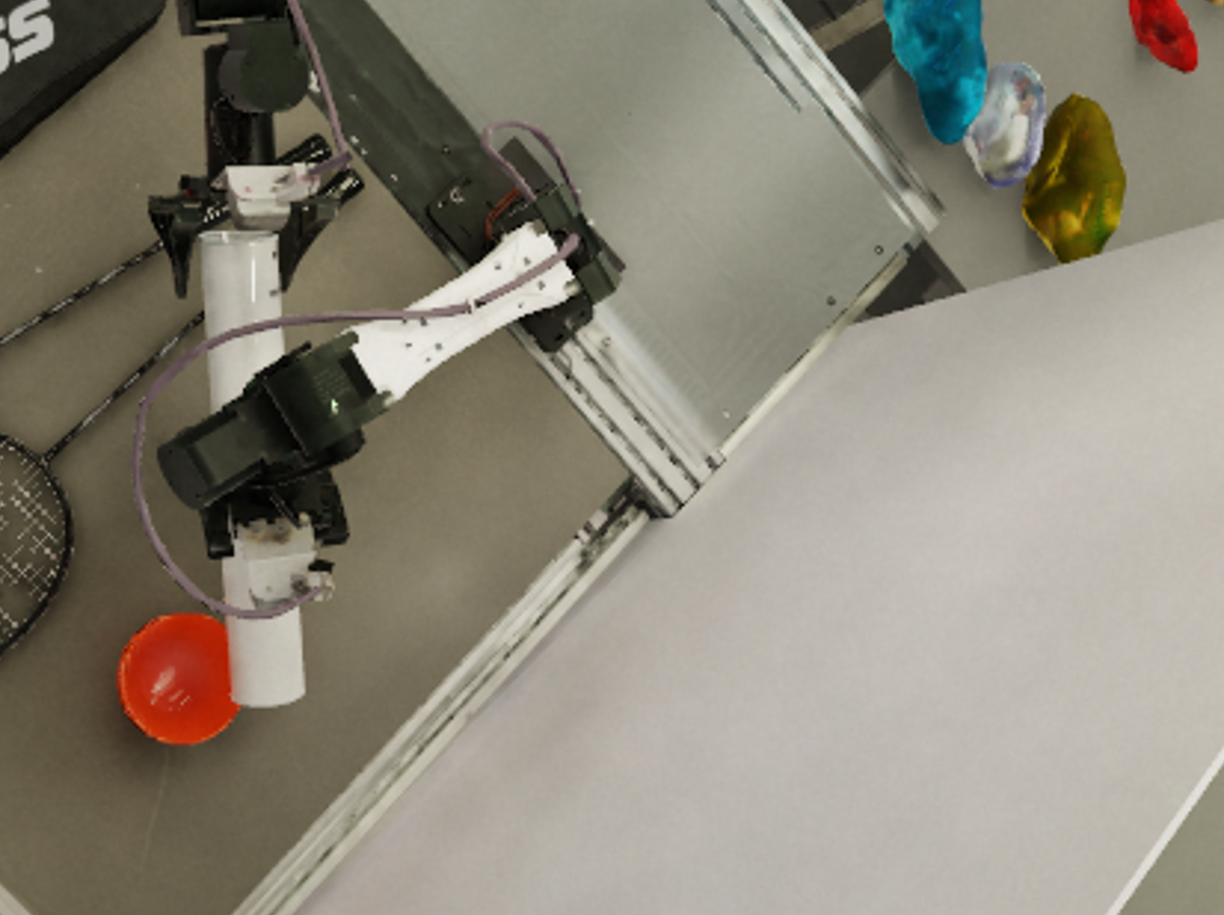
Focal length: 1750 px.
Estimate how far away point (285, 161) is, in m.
1.689
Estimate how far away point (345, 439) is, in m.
1.286
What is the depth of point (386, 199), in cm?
175.2
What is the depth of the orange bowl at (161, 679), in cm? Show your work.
Physical span ≈ 11.4 cm
Opposite edges: (167, 616), (187, 742)
Span in the image = √((187 − 167)² + (742 − 616)²) = 128 px
Distance = focal length × physical span / span in the image = 1750 × 11.4 / 128 = 155.9 cm
